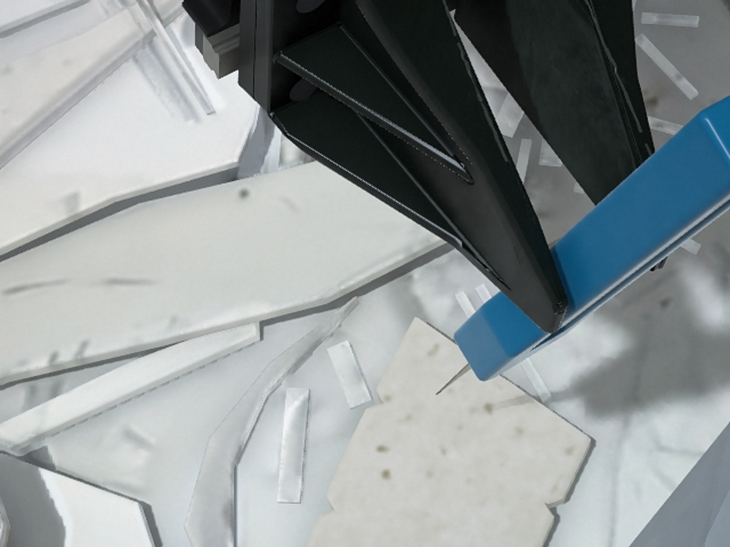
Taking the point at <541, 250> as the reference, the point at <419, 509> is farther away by 0.173 m.
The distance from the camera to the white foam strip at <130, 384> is 0.554 m.
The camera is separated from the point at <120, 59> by 0.584 m.
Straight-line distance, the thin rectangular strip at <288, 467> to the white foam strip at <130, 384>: 0.057 m.
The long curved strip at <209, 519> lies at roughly 0.537 m from the camera.
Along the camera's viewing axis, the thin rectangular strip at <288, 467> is 0.542 m out.
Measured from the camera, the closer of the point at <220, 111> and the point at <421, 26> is the point at <421, 26>.
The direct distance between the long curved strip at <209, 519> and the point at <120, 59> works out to 0.158 m.
